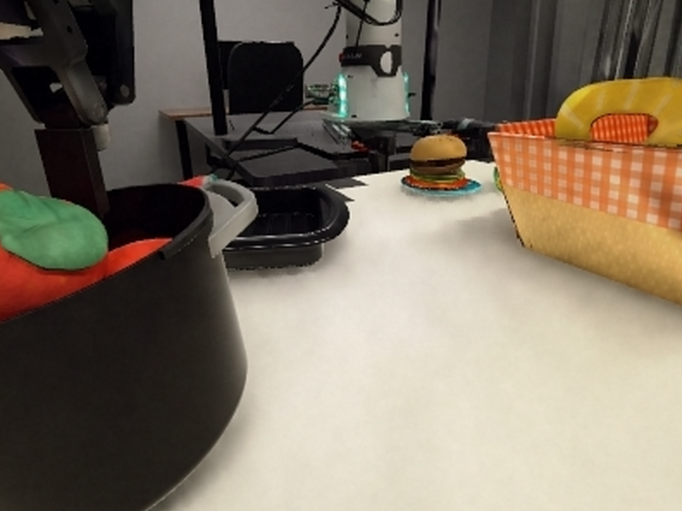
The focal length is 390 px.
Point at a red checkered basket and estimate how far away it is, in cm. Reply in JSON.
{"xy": [639, 160], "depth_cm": 22.6}
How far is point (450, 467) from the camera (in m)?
0.145
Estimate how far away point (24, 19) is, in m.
0.129
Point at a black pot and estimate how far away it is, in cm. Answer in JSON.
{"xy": [19, 465], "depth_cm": 9.8}
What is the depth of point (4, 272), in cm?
11.6
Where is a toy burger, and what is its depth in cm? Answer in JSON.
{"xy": [443, 164], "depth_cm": 46.9}
